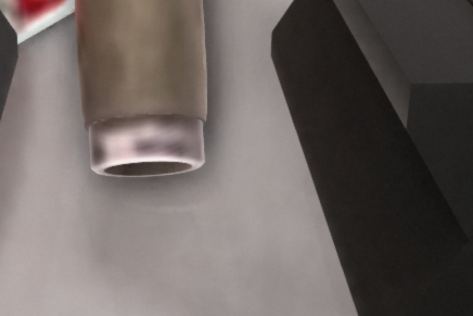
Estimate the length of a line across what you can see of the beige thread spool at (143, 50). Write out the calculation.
Physical span ≈ 1.7 cm
Edge pixels: (77, 55), (204, 47)
Span in pixels = √((204 − 77)² + (55 − 47)²) = 127 px
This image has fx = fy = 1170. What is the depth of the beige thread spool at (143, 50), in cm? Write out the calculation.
Distance = focal length × physical span ÷ span in pixels = 1170 × 1.7 ÷ 127 = 15.7 cm
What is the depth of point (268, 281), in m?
0.162
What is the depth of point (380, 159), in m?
0.088
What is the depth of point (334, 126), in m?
0.101
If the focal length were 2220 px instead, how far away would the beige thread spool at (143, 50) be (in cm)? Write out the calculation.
Distance = focal length × physical span ÷ span in pixels = 2220 × 1.7 ÷ 127 = 29.7 cm
